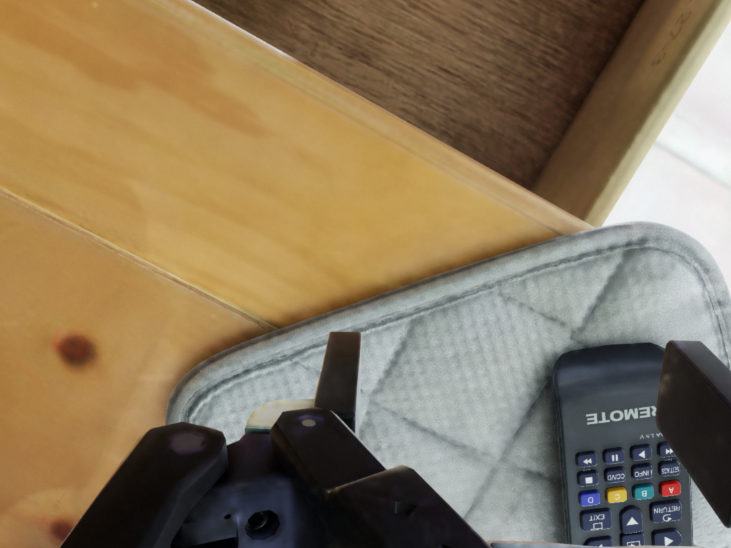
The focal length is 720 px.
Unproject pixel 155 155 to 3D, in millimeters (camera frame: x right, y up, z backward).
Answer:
(-72, 41, -247)

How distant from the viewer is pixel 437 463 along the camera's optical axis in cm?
26.4

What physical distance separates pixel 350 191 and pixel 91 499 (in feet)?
0.515

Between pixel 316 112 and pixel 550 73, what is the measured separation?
0.290 m

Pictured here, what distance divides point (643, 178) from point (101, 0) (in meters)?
1.033

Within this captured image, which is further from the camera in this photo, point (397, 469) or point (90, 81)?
point (90, 81)

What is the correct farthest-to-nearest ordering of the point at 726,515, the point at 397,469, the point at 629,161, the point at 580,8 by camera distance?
the point at 580,8 → the point at 629,161 → the point at 726,515 → the point at 397,469

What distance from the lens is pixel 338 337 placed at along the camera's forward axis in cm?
15.4

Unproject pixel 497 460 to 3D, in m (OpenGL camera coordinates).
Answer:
(0.049, -0.069, -0.267)

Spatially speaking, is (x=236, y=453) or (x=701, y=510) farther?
(x=701, y=510)

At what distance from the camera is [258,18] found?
472 millimetres

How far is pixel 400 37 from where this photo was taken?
47.6cm

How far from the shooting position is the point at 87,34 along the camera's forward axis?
0.237 metres

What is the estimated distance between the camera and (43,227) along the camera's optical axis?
0.253 m

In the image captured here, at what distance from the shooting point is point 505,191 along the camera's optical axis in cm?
25.3

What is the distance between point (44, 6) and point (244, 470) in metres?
0.191

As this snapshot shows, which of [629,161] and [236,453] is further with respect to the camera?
[629,161]

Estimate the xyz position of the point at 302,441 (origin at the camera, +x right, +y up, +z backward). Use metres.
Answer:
(-0.010, -0.026, -0.111)

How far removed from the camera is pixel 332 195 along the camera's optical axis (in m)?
0.251

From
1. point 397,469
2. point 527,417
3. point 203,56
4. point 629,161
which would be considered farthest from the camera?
point 629,161

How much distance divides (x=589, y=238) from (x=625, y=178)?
0.153 metres

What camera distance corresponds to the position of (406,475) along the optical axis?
96mm

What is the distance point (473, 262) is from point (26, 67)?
166 mm
